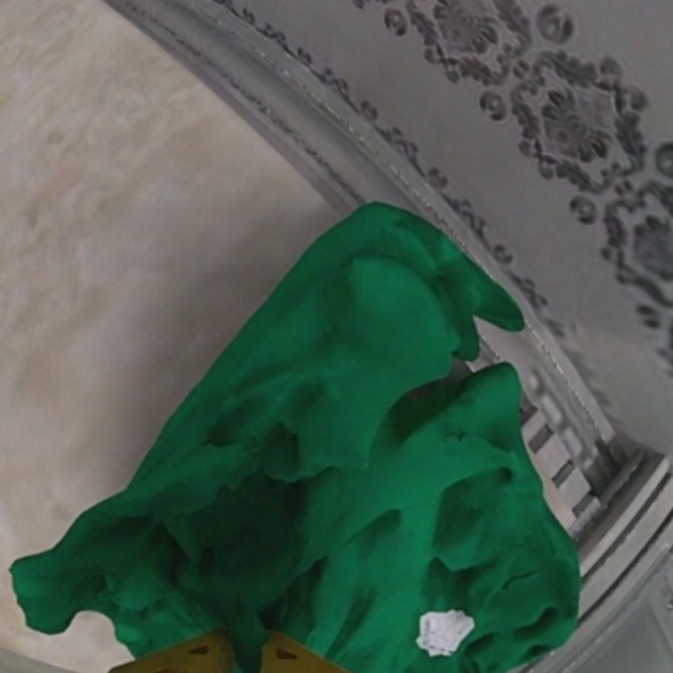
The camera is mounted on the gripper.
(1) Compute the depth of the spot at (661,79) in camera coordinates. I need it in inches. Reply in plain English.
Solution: The spot at (661,79) is at a depth of 3.2 inches.
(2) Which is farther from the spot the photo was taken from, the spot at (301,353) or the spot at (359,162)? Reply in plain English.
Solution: Comparing the spot at (359,162) and the spot at (301,353), the more distant object is the spot at (359,162).
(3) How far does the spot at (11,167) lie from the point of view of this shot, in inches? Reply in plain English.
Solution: The spot at (11,167) lies at roughly 6.8 inches from the camera.
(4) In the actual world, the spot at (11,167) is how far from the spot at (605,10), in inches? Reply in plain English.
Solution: The vector from the spot at (11,167) to the spot at (605,10) has a length of 11.2 inches.
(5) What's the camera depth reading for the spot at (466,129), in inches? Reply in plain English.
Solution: Seen from the camera, the spot at (466,129) lies at a depth of 7.1 inches.
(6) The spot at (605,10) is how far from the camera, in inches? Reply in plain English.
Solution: The spot at (605,10) lies at roughly 3.1 inches from the camera.
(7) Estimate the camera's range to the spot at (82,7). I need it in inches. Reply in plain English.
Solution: The distance between the lens and the spot at (82,7) is 7.1 inches.
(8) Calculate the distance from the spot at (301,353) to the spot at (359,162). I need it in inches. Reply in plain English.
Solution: Measured in 3D, the distance from the spot at (301,353) to the spot at (359,162) is 7.2 inches.
